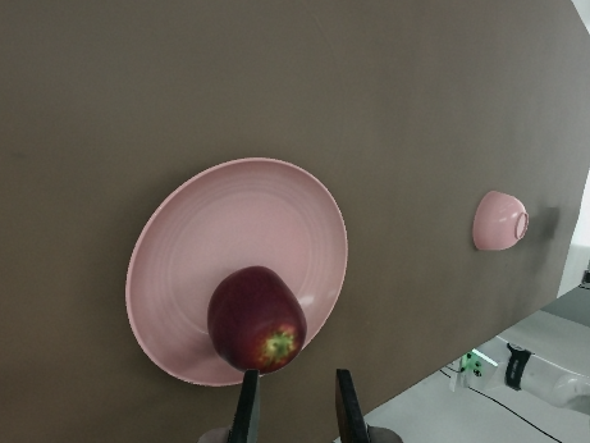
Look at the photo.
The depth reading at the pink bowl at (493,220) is 46.9 cm.
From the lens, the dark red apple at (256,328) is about 16.7 cm away.
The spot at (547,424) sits 117.5 cm from the camera.
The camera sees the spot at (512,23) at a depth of 44.0 cm.
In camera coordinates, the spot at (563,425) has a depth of 117.7 cm.
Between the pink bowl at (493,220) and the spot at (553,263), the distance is 66.1 cm.
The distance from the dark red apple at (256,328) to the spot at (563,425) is 180.8 cm.
